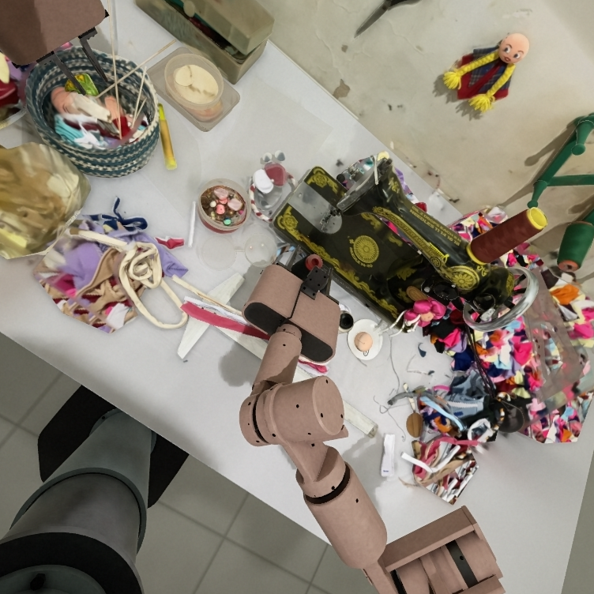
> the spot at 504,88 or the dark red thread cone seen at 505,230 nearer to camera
The dark red thread cone seen at 505,230
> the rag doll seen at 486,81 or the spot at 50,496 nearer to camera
The spot at 50,496
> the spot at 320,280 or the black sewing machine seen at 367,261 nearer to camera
The spot at 320,280
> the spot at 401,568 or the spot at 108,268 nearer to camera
The spot at 401,568
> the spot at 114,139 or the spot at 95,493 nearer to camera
The spot at 95,493
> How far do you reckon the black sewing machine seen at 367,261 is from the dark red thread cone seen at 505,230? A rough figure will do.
~28 cm
